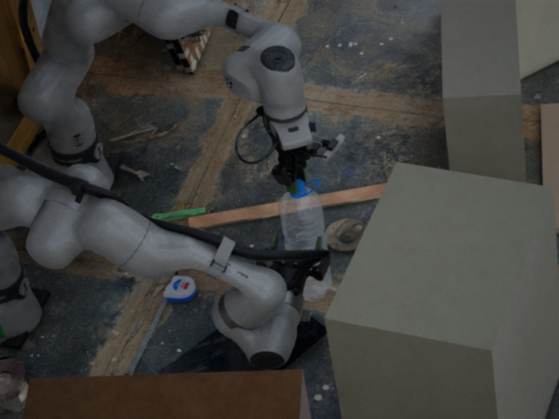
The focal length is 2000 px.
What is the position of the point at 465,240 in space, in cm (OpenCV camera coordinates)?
(34.9, 5.8, 375.7)

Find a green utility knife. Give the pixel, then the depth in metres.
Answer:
(191, 211), 4.637 metres

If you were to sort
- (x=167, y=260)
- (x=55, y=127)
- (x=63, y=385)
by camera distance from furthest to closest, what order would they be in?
(x=55, y=127)
(x=167, y=260)
(x=63, y=385)

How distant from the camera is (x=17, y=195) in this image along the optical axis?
3973 millimetres

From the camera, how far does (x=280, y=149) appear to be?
4.090 meters

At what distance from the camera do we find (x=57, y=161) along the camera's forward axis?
465.1cm

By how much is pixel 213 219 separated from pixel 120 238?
2.399 feet

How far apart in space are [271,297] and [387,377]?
1.101 feet

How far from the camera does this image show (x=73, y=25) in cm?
418.9

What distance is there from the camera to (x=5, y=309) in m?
4.373

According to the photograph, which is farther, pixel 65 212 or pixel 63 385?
pixel 65 212

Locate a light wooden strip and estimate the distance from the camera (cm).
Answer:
(214, 217), 461.6 cm

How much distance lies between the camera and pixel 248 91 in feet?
13.144

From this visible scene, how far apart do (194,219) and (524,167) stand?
0.816m

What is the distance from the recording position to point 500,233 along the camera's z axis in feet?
12.334

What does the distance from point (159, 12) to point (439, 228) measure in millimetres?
768

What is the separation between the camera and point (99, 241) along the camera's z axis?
3.903m

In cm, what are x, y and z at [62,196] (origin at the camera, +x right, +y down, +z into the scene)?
(-42.8, -2.7, 396.0)

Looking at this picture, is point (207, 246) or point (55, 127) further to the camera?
point (55, 127)
